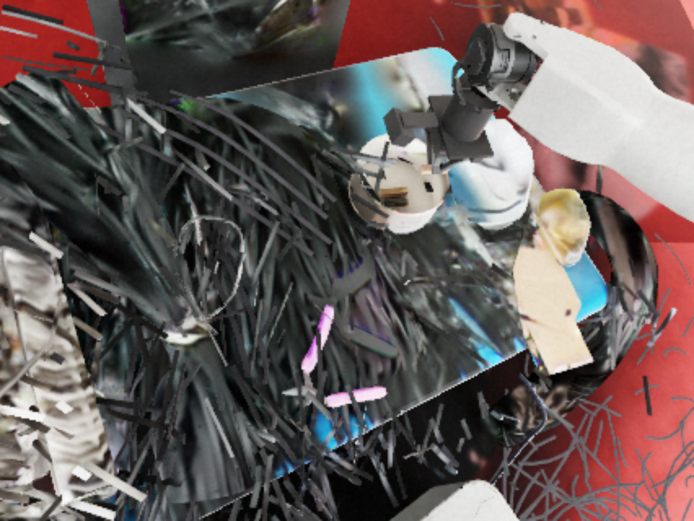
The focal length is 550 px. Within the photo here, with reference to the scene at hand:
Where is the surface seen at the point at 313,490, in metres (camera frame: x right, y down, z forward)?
(-0.044, 0.303, 0.712)

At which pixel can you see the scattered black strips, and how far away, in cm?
[571,391], 107.7 cm

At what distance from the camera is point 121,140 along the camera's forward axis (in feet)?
2.445

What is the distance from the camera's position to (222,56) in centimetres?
104.0

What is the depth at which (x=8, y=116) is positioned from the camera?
0.660 meters

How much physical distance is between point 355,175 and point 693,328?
49.50 inches

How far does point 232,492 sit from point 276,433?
0.265ft

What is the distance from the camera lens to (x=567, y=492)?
4.172 ft

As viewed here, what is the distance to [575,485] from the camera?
128.3 centimetres

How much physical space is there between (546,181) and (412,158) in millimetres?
900

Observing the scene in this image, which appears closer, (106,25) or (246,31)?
(246,31)

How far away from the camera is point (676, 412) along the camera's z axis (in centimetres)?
143.0

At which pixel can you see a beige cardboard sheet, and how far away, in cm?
[541, 297], 89.0 cm

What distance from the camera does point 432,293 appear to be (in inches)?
33.56

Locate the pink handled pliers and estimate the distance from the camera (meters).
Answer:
(311, 355), 0.729 meters

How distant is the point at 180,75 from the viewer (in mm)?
1057

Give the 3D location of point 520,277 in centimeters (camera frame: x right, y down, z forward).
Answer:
(28.6, 2.9, 89.7)

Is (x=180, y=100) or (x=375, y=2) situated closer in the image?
(x=180, y=100)

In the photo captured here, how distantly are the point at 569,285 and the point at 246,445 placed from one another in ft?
1.927

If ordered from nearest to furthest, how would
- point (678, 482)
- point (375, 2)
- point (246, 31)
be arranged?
point (246, 31), point (678, 482), point (375, 2)
